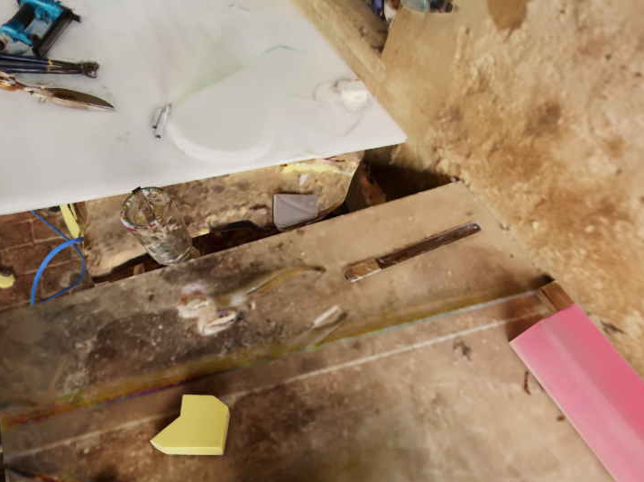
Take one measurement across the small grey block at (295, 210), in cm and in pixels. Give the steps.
Physical size ≈ 8.7 cm
Endpoints: (272, 210), (317, 210)
Apparent size = 317 − 272 = 45 px
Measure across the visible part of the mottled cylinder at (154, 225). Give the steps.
Physical size ≈ 13.9 cm
Endpoints: (135, 188), (174, 264)
Apparent size = √((174 − 135)² + (264 − 188)²) = 85 px
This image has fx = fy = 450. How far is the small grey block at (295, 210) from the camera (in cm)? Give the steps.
Depth = focal length × physical size ÷ apparent size = 450 × 8.7 ÷ 45 = 87.0 cm
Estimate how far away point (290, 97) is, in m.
1.037
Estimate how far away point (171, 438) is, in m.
0.571
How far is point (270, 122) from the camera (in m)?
0.971
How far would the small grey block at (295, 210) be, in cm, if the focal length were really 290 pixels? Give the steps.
Depth = focal length × physical size ÷ apparent size = 290 × 8.7 ÷ 45 = 56.1 cm
